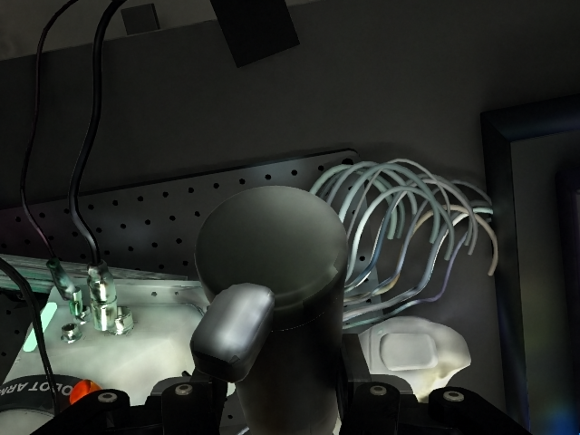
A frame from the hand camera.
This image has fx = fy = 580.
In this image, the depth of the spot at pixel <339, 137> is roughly 22 inches.
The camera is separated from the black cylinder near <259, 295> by 5 inches.
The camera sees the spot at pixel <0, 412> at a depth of 18 inches.
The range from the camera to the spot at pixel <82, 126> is 22 inches.
